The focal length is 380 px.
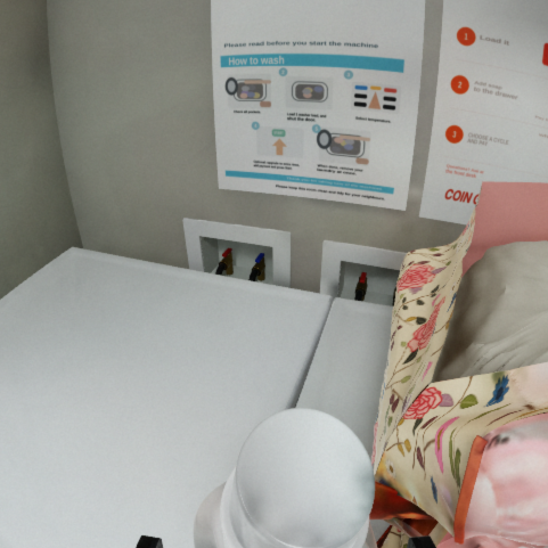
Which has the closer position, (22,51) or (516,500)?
(516,500)

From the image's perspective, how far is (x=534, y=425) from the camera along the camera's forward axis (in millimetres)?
151

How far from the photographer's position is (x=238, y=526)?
10.4cm

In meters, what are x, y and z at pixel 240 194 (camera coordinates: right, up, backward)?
(-0.073, 0.175, -0.825)

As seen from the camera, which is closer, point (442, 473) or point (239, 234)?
point (442, 473)

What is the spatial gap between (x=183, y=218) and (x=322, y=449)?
851mm

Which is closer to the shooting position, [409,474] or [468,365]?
[409,474]

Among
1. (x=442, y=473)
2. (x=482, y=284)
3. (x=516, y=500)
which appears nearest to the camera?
(x=516, y=500)

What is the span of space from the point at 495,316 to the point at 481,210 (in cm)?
20.5

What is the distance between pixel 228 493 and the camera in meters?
0.12

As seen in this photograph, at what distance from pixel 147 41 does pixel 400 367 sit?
0.81m

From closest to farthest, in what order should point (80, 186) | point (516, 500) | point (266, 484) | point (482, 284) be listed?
point (266, 484), point (516, 500), point (482, 284), point (80, 186)

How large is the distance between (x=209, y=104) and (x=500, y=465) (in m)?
0.78

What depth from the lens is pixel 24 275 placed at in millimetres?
883

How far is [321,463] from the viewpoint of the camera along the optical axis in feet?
0.36

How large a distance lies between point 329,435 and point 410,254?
0.39 metres

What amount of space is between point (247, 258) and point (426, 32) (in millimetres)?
697

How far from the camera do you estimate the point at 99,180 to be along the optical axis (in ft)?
3.09

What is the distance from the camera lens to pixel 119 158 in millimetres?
884

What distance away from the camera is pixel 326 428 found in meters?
0.12

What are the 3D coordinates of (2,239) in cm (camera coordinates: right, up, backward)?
(-68.7, 8.5, -79.4)

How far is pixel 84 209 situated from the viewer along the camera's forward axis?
3.328ft

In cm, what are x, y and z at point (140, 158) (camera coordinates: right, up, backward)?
(-32.6, 27.9, -86.3)
